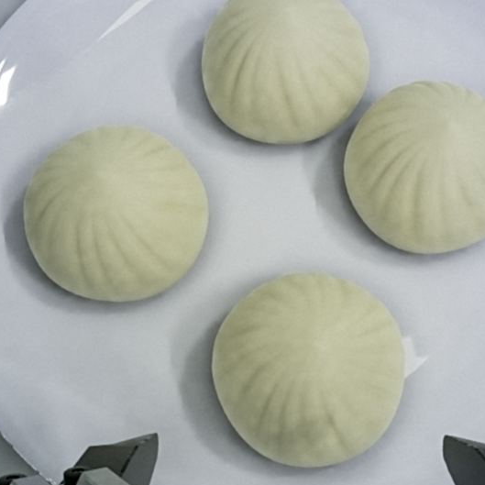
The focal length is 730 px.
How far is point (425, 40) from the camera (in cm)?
36.4
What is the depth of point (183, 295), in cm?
32.3
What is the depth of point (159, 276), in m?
0.302
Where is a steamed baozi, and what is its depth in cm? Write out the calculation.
Position in the image: (299, 336)
Endpoints: (308, 272), (308, 467)
Size in the image = 467 - 272 = 195 px
True size ≈ 7.5 cm
Depth = focal length × true size / size in the image = 730 × 7.5 / 195 = 28.1 cm
